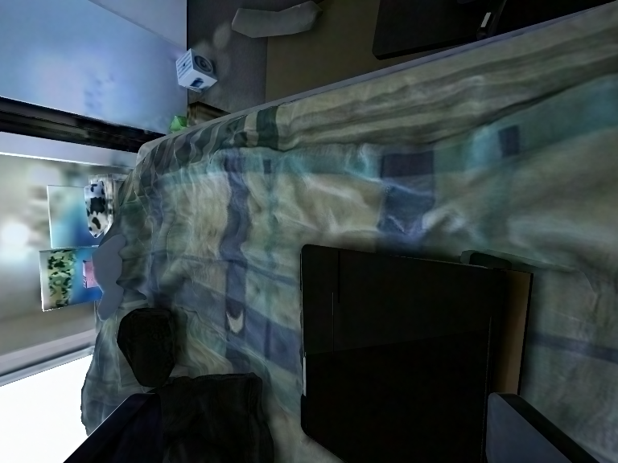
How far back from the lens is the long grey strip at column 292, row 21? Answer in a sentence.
The long grey strip at column 292, row 21 lies at roughly 1456 mm from the camera.

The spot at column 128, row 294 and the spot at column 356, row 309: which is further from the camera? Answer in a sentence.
Looking at the spot at column 128, row 294 and the spot at column 356, row 309, the one further back is the spot at column 128, row 294.

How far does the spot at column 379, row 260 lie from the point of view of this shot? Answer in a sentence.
The scene depth at the spot at column 379, row 260 is 275 mm.

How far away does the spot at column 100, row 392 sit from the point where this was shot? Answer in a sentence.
Relative to the camera, the spot at column 100, row 392 sits at a depth of 702 mm.

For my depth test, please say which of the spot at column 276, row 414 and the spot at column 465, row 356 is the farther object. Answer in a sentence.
In this photo, of the spot at column 276, row 414 and the spot at column 465, row 356, the more distant one is the spot at column 276, row 414.

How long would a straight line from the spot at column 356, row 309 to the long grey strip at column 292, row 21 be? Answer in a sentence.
Taking depth into account, the spot at column 356, row 309 and the long grey strip at column 292, row 21 are 1776 mm apart.

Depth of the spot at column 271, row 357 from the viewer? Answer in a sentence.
The distance between the lens and the spot at column 271, row 357 is 418 mm.

